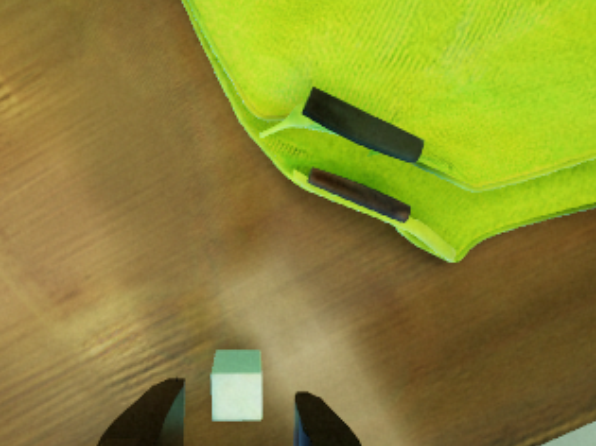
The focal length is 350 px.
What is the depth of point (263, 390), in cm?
18.2
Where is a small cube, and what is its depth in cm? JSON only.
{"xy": [243, 386], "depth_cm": 15.6}
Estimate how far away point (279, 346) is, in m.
0.178
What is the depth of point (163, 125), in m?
0.162
